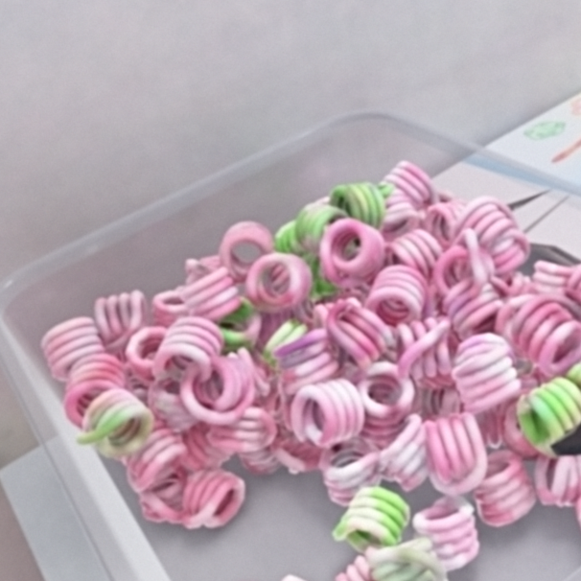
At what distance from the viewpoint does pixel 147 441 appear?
0.58 meters

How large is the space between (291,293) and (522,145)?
342 millimetres

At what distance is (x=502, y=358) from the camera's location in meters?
0.50

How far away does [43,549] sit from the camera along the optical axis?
65.0 cm

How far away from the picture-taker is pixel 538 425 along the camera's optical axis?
19.87 inches

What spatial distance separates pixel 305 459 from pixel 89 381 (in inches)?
5.60

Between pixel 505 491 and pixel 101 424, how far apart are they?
9.16 inches

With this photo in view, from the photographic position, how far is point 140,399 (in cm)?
62.4

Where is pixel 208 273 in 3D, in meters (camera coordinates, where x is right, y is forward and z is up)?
(-0.055, 0.643, 0.013)

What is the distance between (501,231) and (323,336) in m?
0.14

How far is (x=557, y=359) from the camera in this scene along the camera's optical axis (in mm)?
517

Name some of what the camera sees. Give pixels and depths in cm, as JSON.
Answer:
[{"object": "pink coiled toy", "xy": [361, 274], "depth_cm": 59.7}]

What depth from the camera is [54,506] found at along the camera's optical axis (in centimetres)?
68.1

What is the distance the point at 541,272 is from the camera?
21.98 inches

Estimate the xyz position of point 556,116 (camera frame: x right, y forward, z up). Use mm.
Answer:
(260, 854, 170)
